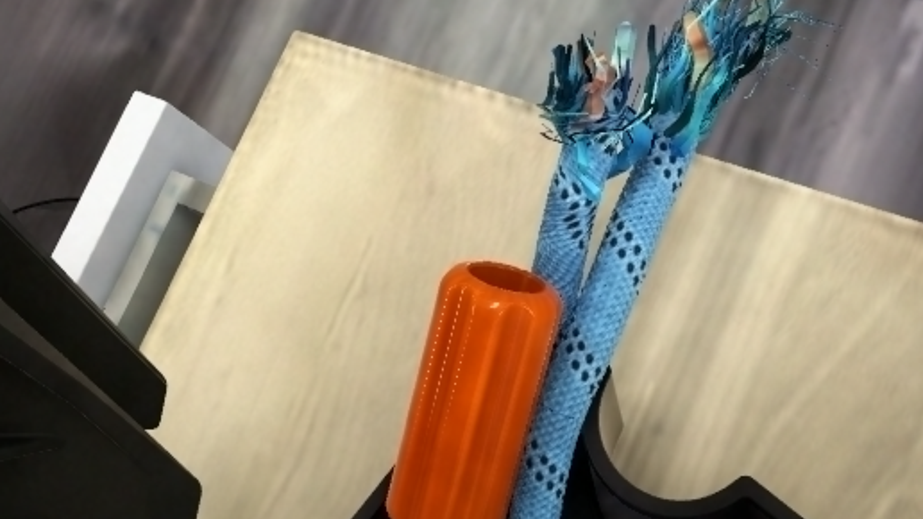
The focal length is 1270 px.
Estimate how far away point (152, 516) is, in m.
0.24
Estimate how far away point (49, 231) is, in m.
1.54
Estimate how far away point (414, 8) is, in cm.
145.8
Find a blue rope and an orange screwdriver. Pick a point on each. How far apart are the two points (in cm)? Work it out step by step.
Blue rope: at (693, 81), depth ≈ 31.1 cm
Orange screwdriver: at (469, 373), depth ≈ 28.3 cm
Difference in the image plane ≈ 8.8 cm
Depth difference = 31.1 - 28.3 = 2.8 cm
Straight-line distance = √(difference in the image plane² + depth difference²) = √(8.8² + 2.8²) = 9.2 cm
